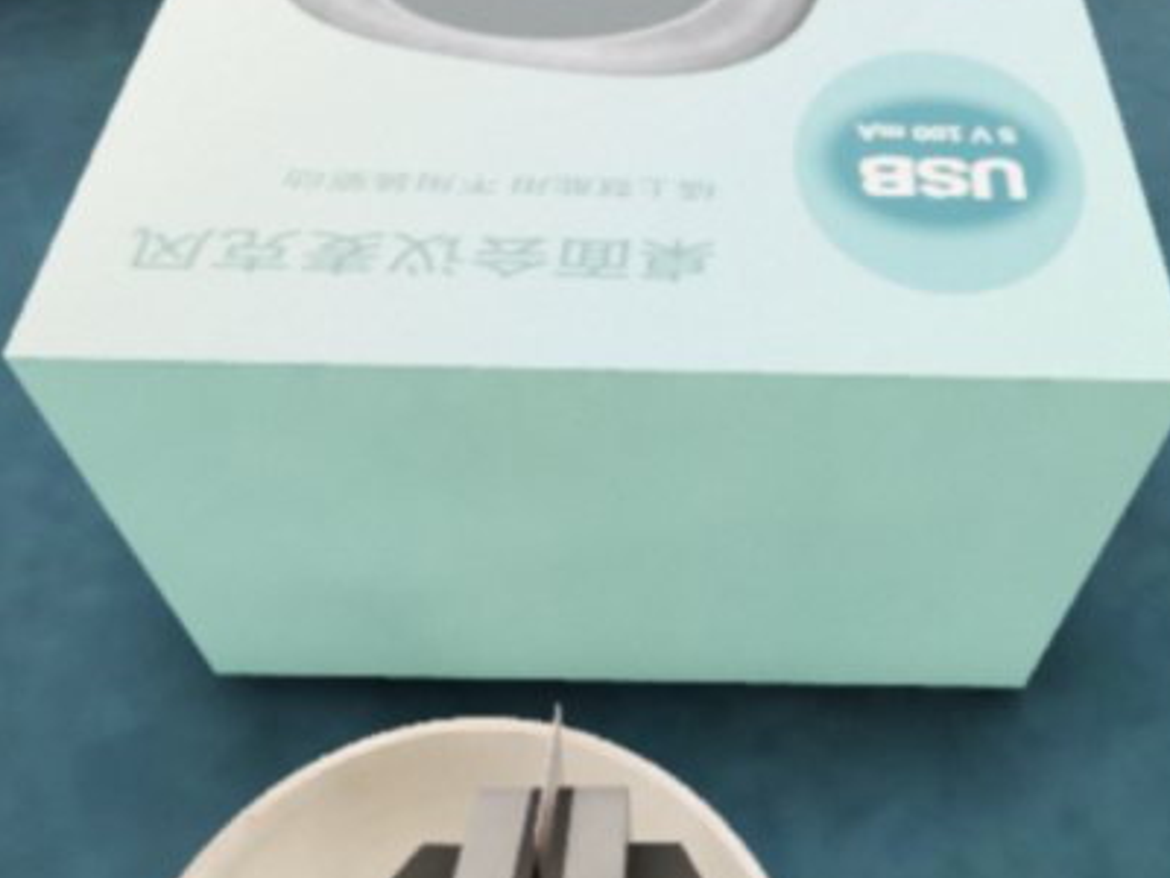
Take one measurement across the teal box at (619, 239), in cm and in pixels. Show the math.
True span ≈ 16.1 cm
Opposite edges: (59, 230), (1157, 248)
Span in the image = √((1157 - 59)² + (248 - 230)²) = 1098 px
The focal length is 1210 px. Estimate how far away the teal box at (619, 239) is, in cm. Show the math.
Depth = focal length · true span / span in the image = 1210 · 16.1 / 1098 = 17.7 cm
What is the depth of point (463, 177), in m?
0.18
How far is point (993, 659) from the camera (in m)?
0.23
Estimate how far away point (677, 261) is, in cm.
17.5
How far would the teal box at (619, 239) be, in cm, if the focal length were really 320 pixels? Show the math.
Depth = focal length · true span / span in the image = 320 · 16.1 / 1098 = 4.7 cm
